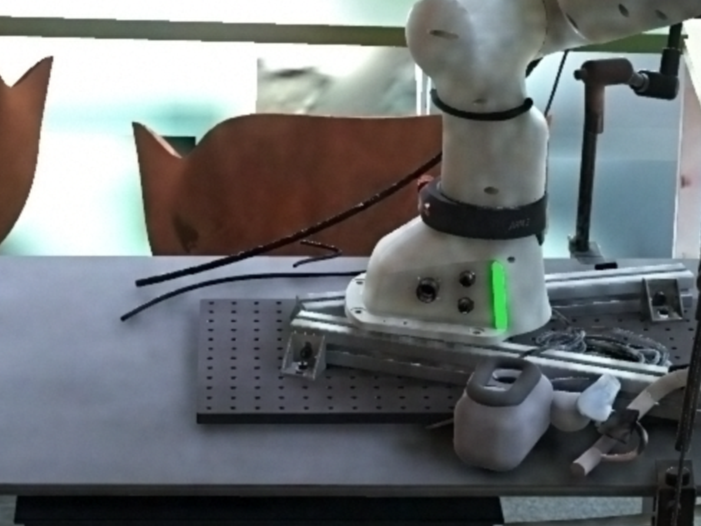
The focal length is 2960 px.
Checking: how far is the headset at pixel [517, 398] from my camera right now?
around 2.96 metres

What is the Euclidean distance between the headset at pixel [517, 398] and the grey cable coil at pixel [589, 347]?
around 0.29 metres

More than 1.8 metres between the camera and pixel [568, 420]?
yes

